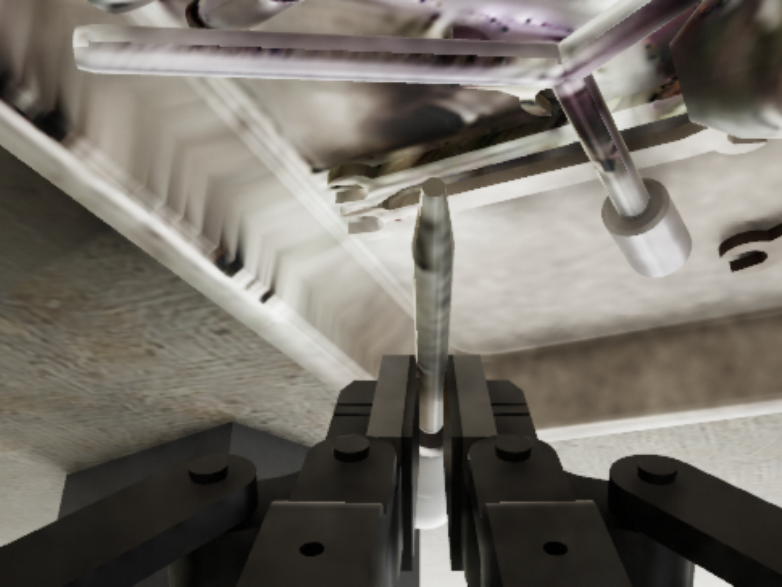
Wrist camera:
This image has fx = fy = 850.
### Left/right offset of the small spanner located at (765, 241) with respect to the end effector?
Compared with the fingertips, the small spanner located at (765, 241) sits off to the side by 9.9 cm right.

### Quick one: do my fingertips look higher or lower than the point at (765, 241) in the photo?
The fingertips are lower in the photo.

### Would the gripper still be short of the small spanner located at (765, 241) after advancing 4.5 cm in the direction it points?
Yes.

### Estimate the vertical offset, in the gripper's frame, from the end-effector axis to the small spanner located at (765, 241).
Seen from the wrist camera, the small spanner located at (765, 241) sits off the gripper axis vertically, at 0.9 cm up.

